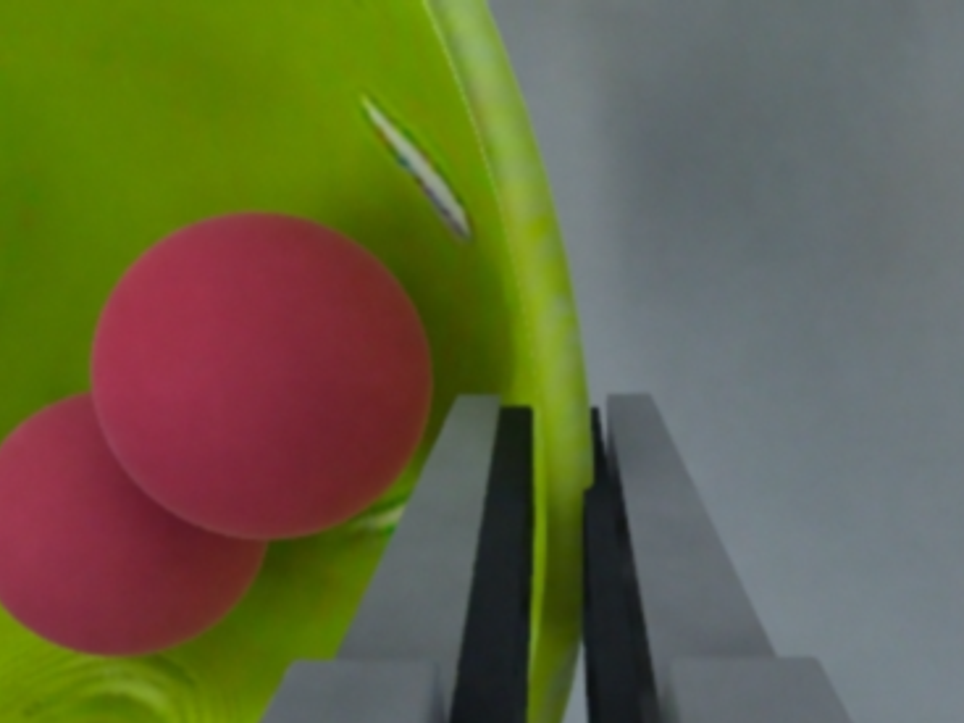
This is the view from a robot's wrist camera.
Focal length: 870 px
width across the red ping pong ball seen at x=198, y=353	3.7 cm.
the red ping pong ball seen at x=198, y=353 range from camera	8.8 cm.
